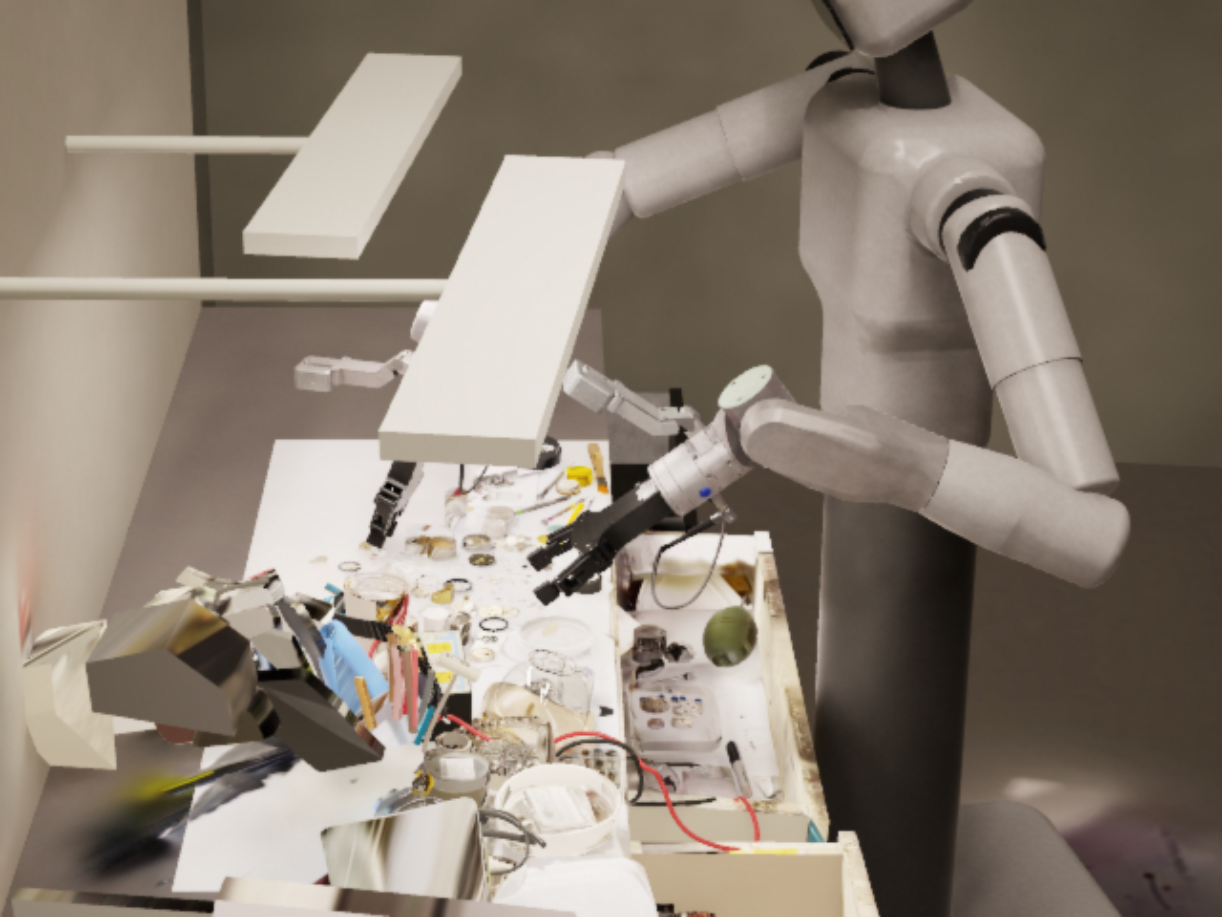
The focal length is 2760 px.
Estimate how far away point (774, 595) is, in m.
3.15
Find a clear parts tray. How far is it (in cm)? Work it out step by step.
Location: (690, 742)
Edges: (630, 718), (719, 718)
Span in the image = 719 - 630 = 89 px
Physical span ≈ 9.9 cm
Distance from the camera = focal length · physical span / span in the image = 2760 · 9.9 / 89 = 307.0 cm
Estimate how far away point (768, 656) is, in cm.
310.2
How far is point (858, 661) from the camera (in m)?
3.03
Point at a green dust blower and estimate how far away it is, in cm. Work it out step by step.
Location: (734, 637)
Edges: (718, 611), (743, 660)
Span in the image = √((743 - 718)² + (660 - 611)²) = 55 px
Physical span ≈ 6.5 cm
Distance from the camera = focal length · physical span / span in the image = 2760 · 6.5 / 55 = 326.2 cm
